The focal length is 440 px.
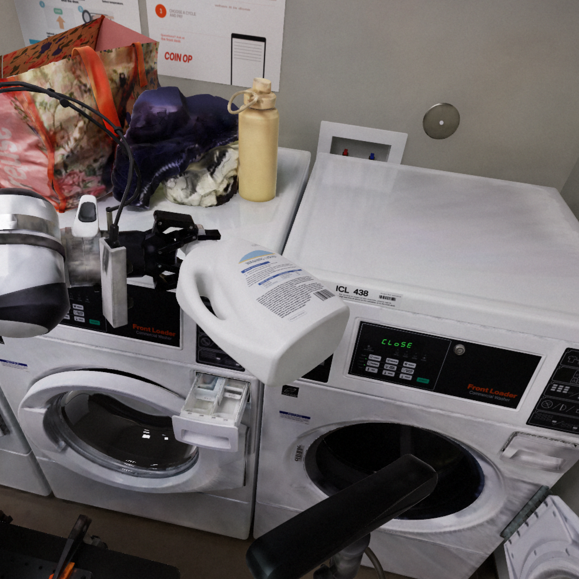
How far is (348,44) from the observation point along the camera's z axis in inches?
49.86

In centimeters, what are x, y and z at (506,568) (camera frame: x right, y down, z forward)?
(66.6, 85.5, 136.0)

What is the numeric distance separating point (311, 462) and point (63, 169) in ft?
3.04

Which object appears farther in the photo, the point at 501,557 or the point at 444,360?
the point at 501,557

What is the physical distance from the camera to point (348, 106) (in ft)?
4.49

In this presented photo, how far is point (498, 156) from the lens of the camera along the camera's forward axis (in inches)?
54.27

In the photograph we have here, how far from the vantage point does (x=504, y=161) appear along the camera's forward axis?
54.52 inches

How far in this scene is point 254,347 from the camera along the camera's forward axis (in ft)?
1.76

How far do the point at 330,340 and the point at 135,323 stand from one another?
1.622 ft

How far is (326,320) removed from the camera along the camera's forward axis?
1.860 feet

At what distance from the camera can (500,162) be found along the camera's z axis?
1.39 m

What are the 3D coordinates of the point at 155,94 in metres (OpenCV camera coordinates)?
(-0.303, -0.441, 0.998)

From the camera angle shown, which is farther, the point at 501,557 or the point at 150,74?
the point at 501,557

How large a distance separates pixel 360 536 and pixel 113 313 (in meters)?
0.43

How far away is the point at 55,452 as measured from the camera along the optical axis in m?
1.21

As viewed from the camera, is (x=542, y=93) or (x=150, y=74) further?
(x=542, y=93)

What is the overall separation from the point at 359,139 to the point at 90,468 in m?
1.28
